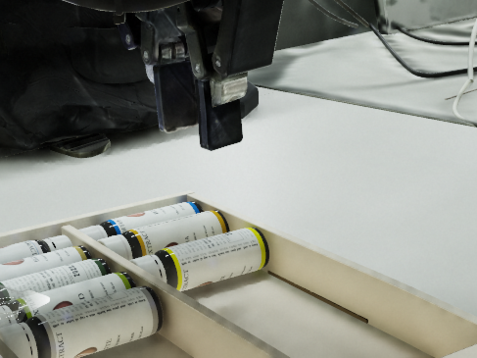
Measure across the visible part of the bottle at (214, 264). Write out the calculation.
Actual size ~ 2.3 cm
Edge pixels: (207, 237), (218, 280)
Size in the image = sqrt((218 - 207)**2 + (280 - 237)**2) = 44 px
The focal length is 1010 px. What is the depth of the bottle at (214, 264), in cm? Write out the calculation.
Depth = focal length * actual size / size in the image = 1010 * 2.3 / 44 = 52.8 cm
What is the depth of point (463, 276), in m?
0.536
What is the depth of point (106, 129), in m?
0.844
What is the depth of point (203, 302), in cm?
51.8
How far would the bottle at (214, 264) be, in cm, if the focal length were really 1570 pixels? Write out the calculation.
Depth = focal length * actual size / size in the image = 1570 * 2.3 / 44 = 82.1 cm
